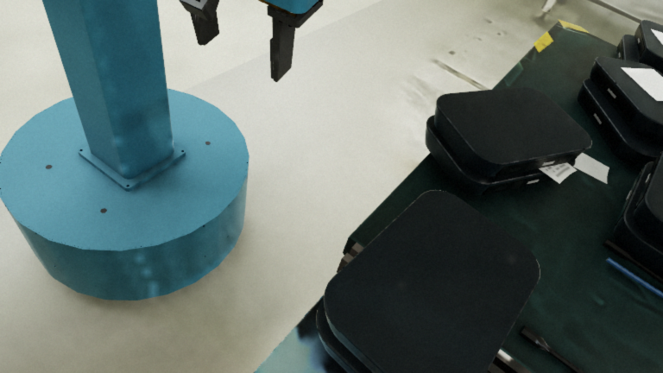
How far away from the viewer does the blue cable at <647, 287> sit (inches)? Roughly is fine.
Approx. 16 inches
The black box at <501, 146> — depth (inches)? Roughly is fine.
Approx. 16 inches
does pixel <162, 342> sit further than 60 inches away from the lens
No
which one closer to camera, pixel <18, 281> or pixel <293, 70>?
Pixel <18, 281>
Tell me how far into the scene pixel <649, 359> sits, measured from the camera. Measure in inches. Roughly is fine.
Approx. 14 inches
What distance separates pixel <269, 287> from the black box at <501, 146> (inches)? Roughly is fine.
Approx. 35 inches
Quick one: depth of pixel <269, 287> (inches)? Roughly is fine.
Approx. 46 inches
So is pixel <467, 161> further from the camera than 40 inches, would you say?
No
